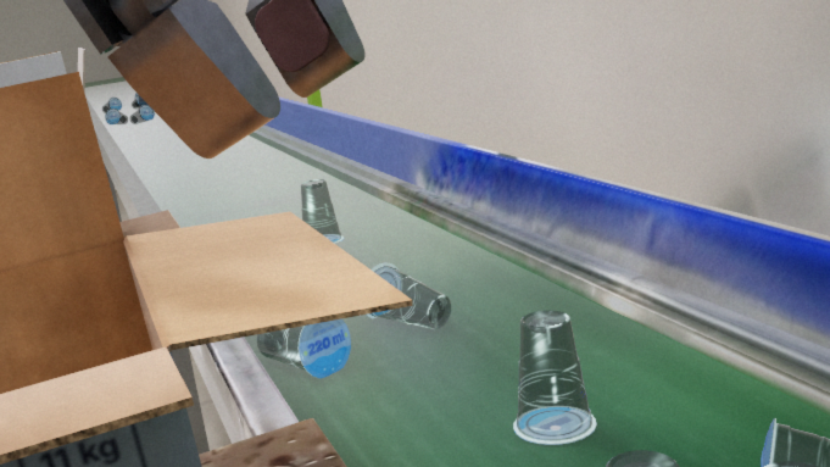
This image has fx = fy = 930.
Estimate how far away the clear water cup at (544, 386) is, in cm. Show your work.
Physical span ~ 9.8 cm
Edges: (526, 314), (559, 443)
Apparent span = sqrt((559 - 526)**2 + (443 - 314)**2) = 133 px
Distance from the camera = focal length * physical span / apparent span = 930 * 9.8 / 133 = 68.5 cm
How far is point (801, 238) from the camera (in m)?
0.712
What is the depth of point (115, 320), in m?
0.567
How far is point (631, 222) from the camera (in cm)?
92.8
